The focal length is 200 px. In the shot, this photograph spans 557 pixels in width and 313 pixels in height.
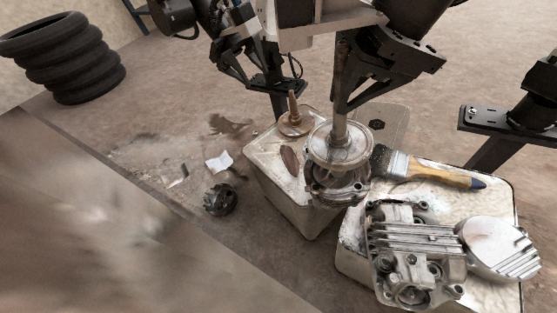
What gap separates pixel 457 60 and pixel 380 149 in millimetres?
991

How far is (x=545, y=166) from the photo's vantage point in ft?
2.005

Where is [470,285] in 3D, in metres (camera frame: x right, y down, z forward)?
(0.272, 0.183, 0.284)

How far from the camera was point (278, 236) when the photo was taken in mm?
631

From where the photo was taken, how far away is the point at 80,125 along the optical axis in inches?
50.70

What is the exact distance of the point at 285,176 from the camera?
17.85 inches

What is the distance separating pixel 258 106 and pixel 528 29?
4.765 feet

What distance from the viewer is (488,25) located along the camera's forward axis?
1128 mm

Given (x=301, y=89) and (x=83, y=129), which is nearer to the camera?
(x=301, y=89)

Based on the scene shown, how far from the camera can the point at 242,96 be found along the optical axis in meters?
1.152

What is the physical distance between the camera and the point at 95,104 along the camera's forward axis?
1.431 metres

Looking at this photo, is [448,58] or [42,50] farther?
[42,50]

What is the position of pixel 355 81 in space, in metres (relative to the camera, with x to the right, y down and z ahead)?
(0.077, -0.075, 0.200)

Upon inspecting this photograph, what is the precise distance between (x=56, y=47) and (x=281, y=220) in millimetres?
1703

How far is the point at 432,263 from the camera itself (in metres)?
0.275

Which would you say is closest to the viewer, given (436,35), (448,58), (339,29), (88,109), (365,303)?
(339,29)

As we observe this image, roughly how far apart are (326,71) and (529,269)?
3.567ft
